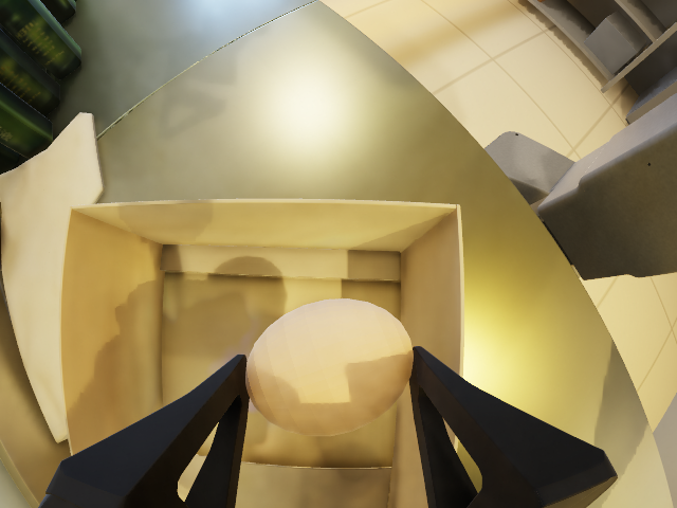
1. Compare the depth of the spot at pixel [353, 123] and the spot at pixel [274, 436]; which is closer to the camera? Format: JSON
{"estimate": "spot at pixel [274, 436]"}
2. Which is farther from the spot the photo was taken from, the spot at pixel [447, 482] or the spot at pixel [555, 377]? Format: JSON
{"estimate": "spot at pixel [555, 377]"}
3. The green bottle at [46, 34] is how far from the spot at pixel [399, 260]? Answer in centimeters. Format: JSON
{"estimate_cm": 52.2}
4. How far does the green bottle at [46, 34] lie from the point of view of this shot? Answer in centimeters. Format: JSON
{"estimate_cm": 23.6}
5. Find the depth of the spot at pixel [399, 260]. Answer in centimeters. Format: JSON
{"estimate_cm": 25.7}
6. the depth at the spot at pixel [349, 73]? Answer in centimeters. Format: JSON
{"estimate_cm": 33.1}
7. Checking: how far is the spot at pixel [90, 419] from my camera right now? Answer in centimeters. Format: JSON
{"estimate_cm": 14.6}
8. What distance is there between the spot at pixel [353, 123] and the spot at pixel [90, 419]? Answer in centimeters. Format: JSON
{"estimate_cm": 34.1}
